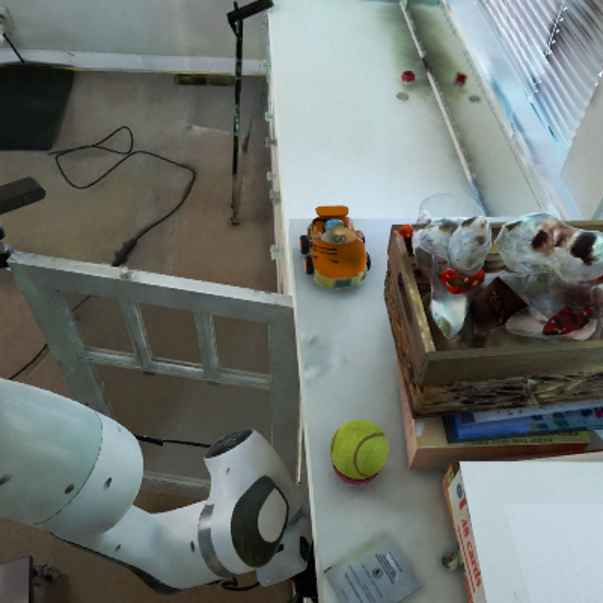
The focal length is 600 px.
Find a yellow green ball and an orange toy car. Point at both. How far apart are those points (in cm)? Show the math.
Yellow green ball: at (352, 454), depth ≈ 62.2 cm
Orange toy car: at (341, 241), depth ≈ 84.9 cm
Gap across the image ≈ 24.6 cm
Depth gap = 84.9 - 62.2 = 22.7 cm
Distance = √(gap across the image² + depth gap²) = √(24.6² + 22.7²) = 33.5 cm
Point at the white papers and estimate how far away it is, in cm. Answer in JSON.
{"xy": [585, 484], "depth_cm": 58.3}
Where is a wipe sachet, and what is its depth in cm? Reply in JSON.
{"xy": [377, 570], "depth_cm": 61.7}
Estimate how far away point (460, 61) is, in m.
1.49
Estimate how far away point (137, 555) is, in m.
0.69
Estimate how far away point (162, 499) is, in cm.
169.0
